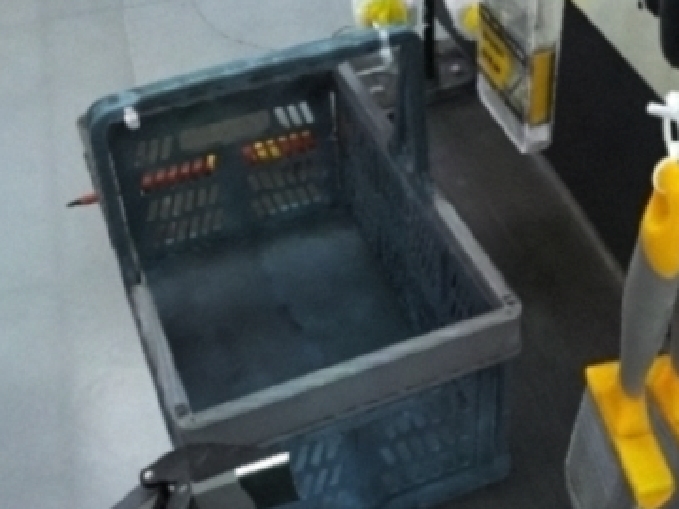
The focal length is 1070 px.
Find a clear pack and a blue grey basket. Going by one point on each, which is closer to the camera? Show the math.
Clear pack: at (506, 80), depth ≈ 55.0 cm
Blue grey basket: at (283, 310), depth ≈ 80.8 cm
Comparison: 55.0 < 80.8
Answer: clear pack
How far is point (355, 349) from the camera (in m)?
0.775
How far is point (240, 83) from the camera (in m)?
0.609
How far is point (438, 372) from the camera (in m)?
0.600
